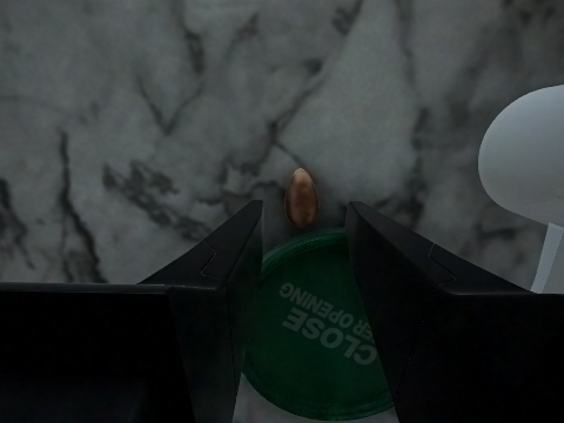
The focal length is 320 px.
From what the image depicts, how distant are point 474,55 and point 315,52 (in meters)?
0.055

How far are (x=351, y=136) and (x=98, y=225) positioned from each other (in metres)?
0.105

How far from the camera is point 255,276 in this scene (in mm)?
90

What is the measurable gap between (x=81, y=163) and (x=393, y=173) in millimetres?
119

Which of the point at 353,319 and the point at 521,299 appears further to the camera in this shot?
the point at 353,319

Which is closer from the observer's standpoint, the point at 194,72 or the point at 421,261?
the point at 421,261

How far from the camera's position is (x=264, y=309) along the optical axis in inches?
5.16

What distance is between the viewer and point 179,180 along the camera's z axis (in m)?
0.122

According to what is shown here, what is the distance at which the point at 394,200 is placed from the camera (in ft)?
0.414

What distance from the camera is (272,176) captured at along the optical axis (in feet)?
0.402

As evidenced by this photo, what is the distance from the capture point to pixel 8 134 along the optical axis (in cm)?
11.5

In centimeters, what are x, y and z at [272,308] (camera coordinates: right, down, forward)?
(-0.4, 4.0, 13.1)

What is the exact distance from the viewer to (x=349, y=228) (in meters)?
0.104

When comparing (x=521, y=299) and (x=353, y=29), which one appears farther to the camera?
(x=353, y=29)

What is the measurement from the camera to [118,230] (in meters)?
0.126

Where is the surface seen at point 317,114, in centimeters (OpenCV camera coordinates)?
(1.3, -3.5, 11.7)

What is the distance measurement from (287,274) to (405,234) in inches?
2.30

